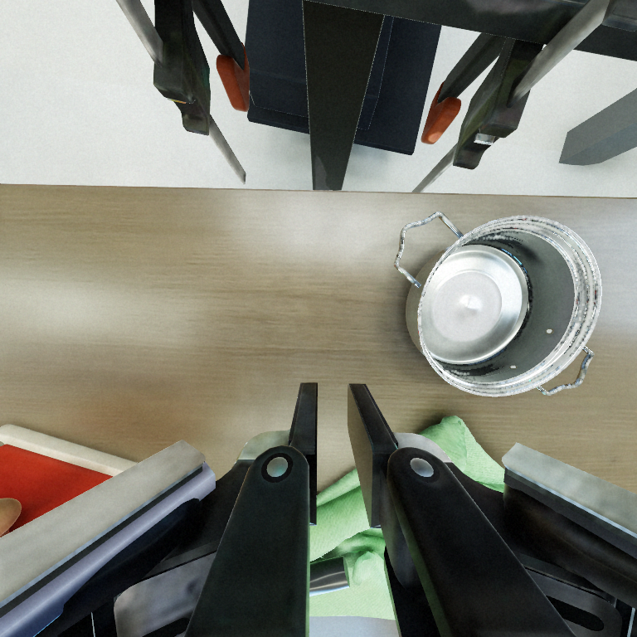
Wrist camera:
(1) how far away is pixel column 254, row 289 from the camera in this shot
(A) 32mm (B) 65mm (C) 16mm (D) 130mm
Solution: (D)
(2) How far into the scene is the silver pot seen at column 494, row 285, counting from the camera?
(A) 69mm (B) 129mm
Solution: (B)
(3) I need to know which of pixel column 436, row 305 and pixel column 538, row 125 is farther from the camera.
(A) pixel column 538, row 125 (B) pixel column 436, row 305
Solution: (A)
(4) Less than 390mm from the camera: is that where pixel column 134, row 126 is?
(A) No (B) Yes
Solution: (A)
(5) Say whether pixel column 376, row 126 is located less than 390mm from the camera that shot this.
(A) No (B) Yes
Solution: (A)
